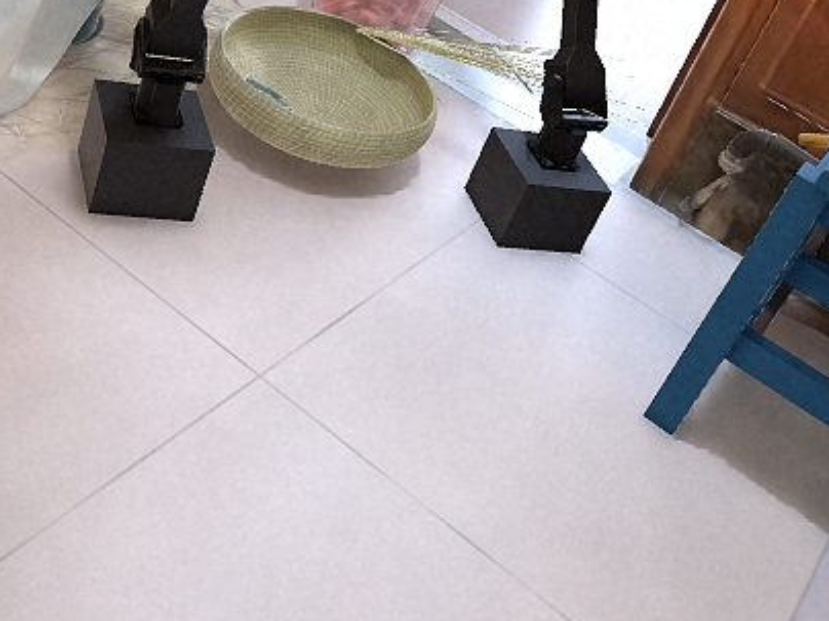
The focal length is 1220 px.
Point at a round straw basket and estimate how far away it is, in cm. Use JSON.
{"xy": [362, 126], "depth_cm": 189.4}
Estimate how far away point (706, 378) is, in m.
1.47
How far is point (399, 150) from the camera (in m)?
1.74
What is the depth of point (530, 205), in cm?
172.8
